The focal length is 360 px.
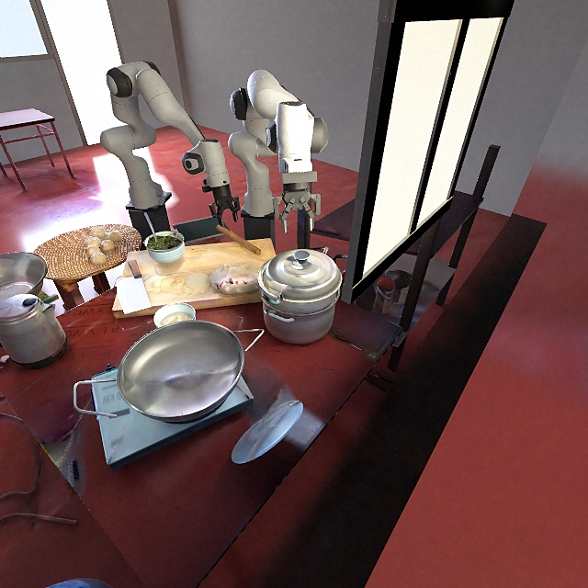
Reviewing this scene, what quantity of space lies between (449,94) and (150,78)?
1.14 m

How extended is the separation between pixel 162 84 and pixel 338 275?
1.01 meters

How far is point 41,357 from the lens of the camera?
1044mm

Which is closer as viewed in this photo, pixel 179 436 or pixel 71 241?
pixel 179 436

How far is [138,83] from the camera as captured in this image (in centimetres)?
136.1

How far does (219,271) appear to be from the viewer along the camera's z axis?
130.1 cm

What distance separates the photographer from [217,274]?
4.248 feet

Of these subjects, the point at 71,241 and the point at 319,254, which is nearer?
the point at 319,254

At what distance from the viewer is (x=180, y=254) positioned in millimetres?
1421

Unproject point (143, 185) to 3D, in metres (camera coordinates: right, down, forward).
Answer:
(-0.753, -0.546, 1.809)

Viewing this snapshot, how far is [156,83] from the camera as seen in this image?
1.36 m

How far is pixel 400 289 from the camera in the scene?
1.54 meters

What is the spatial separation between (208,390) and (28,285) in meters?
1.14

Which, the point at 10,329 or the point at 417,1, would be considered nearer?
the point at 417,1

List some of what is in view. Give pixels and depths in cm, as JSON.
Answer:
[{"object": "dough wrapper", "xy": [168, 281], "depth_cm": 134.4}, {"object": "pot lid", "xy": [307, 281], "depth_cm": 104.8}, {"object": "silver metal pan", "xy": [204, 363], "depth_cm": 97.5}, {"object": "metal steamer pot", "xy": [315, 305], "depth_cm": 105.6}, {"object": "metal kettle", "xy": [43, 333], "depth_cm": 102.1}]

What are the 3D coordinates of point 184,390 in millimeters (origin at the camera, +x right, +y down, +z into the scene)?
(-276, 242, 909)

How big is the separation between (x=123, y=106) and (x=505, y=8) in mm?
1415

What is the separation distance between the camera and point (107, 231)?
6.024 feet
